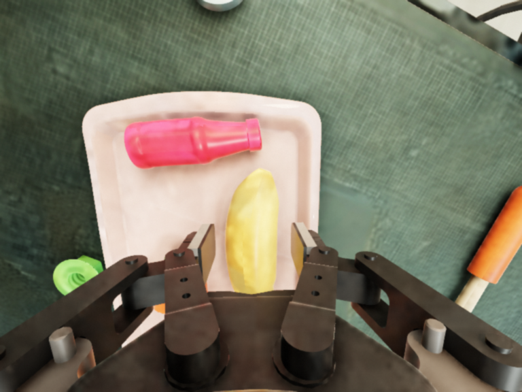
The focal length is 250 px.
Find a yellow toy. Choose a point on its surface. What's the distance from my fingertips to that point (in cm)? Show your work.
Where the fingertips would meet: pixel (253, 240), depth ~ 15.4 cm
Yellow toy: pixel (245, 252), depth ~ 15.3 cm
Ahead = object depth - fingertip depth = 15.3 - 15.4 = -0.1 cm
Right of the fingertips ~ -0.4 cm
Down from the fingertips ~ 0.7 cm
Distance = sqrt(ahead**2 + right**2 + down**2) = sqrt((-0.1)**2 + (-0.4)**2 + 0.7**2) = 0.8 cm
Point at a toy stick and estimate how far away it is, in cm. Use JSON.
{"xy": [501, 248], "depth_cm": 18.3}
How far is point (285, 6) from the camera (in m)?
0.15
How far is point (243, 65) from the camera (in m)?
0.16
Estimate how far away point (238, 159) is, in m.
0.17
